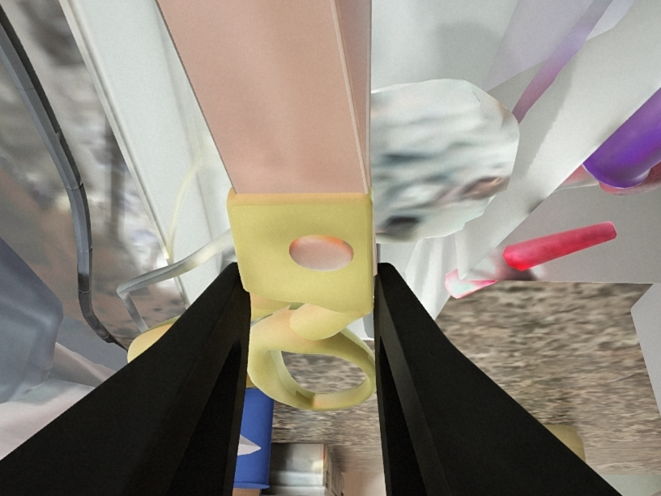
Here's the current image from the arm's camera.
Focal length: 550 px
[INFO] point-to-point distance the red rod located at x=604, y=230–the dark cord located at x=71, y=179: 12.4 cm
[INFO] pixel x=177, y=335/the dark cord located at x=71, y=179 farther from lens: the dark cord located at x=71, y=179
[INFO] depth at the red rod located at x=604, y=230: 12.4 cm
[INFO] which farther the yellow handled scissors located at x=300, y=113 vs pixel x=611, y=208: pixel x=611, y=208
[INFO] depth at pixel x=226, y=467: 9.7 cm
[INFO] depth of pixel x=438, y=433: 6.1 cm
